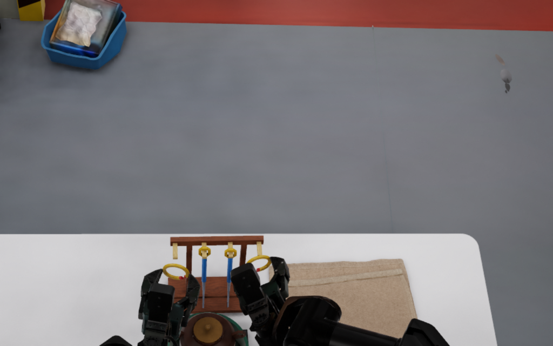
distant one of the ring at (167, 274), the crumpled whitish material at (80, 33) ... The crumpled whitish material.
the blue bin at (119, 35) z-depth ... 409 cm.
the long thin utensil at (230, 262) camera distance ... 243 cm.
nearer to lens (the spot at (224, 124) / the spot at (339, 268)) ... The spot at (339, 268).
estimated depth of the peg stand at (193, 240) ... 241 cm.
the spot at (365, 61) vs the spot at (426, 269) farther ... The spot at (365, 61).
the spot at (89, 147) z-depth ... 383 cm.
straight-line distance the long thin utensil at (230, 262) to the ring at (167, 274) ... 14 cm.
